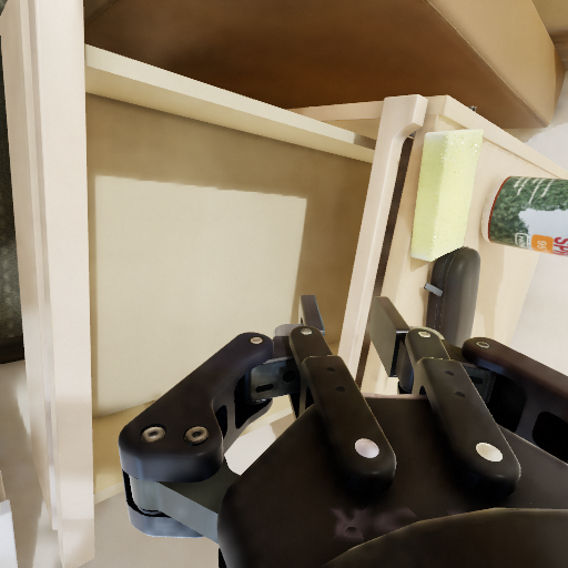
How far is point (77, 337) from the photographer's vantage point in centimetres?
22.1

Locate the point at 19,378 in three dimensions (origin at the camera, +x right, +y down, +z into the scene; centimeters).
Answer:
(-48.3, 17.3, 64.5)

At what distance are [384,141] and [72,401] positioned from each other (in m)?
0.328

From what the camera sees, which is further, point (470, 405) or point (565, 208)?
point (565, 208)

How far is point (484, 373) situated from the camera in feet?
0.385

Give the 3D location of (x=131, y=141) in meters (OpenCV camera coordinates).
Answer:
(-0.138, -0.129, 0.320)

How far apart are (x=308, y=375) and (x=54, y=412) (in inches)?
8.36

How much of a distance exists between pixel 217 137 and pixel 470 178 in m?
0.257

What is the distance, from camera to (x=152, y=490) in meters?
0.078

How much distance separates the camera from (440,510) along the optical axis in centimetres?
6.6

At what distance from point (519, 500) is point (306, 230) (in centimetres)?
45.3

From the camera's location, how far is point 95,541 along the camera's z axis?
39.0 cm

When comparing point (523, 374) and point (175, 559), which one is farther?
point (175, 559)

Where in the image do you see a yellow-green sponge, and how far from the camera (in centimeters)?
(455, 182), 31.9 centimeters

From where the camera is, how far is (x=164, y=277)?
1.247ft

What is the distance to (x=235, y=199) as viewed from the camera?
0.412 m

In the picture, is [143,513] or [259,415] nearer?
[143,513]

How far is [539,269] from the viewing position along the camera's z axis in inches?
28.84
